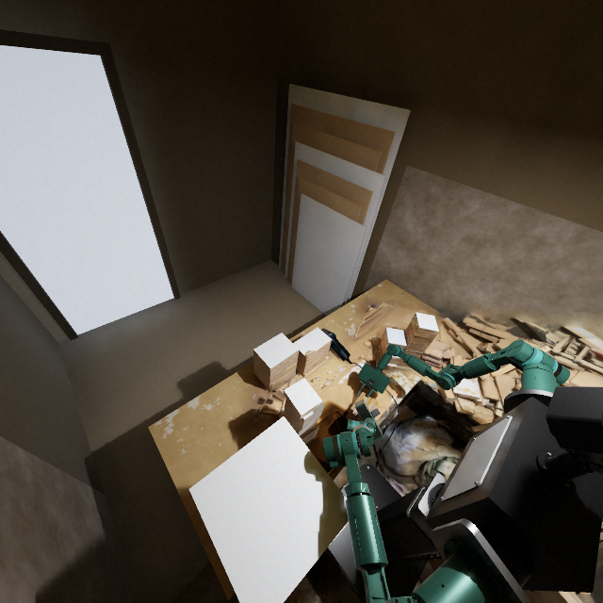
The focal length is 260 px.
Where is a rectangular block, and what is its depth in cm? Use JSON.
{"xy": [308, 399], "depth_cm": 101.9}
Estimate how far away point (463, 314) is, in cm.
194.7
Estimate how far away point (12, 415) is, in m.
1.112
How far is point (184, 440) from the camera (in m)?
1.215
